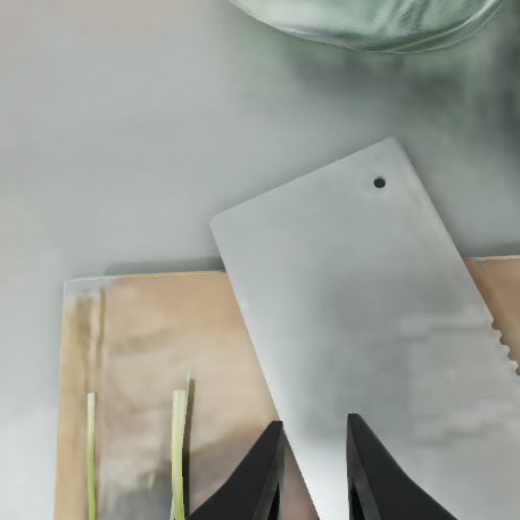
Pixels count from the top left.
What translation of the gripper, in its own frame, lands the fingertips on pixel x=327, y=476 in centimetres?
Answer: right by 0.5cm / down by 5.6cm / forward by 3.7cm
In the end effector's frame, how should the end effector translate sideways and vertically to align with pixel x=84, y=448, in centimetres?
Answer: left by 9.7cm / down by 5.2cm
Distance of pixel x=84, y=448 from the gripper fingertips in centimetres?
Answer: about 11.9cm
